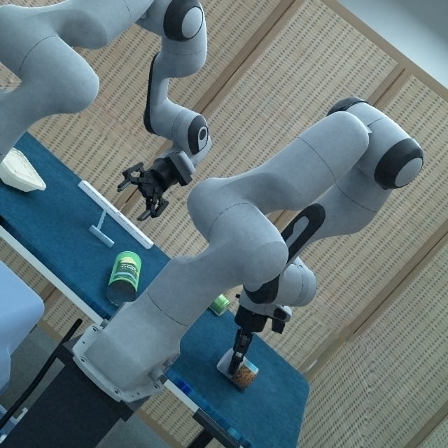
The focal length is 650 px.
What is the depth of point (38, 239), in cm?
149.4
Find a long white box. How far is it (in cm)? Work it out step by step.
Pixel: (140, 235)
Edge pixels: (80, 181), (151, 246)
Apparent span = sqrt((151 - 80)^2 + (246 - 181)^2) = 96 px
True span ≈ 31.1 cm
Depth = focal length * true span / apparent span = 650 * 31.1 / 96 = 210.6 cm
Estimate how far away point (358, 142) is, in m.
1.164
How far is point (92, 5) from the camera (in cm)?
126.3
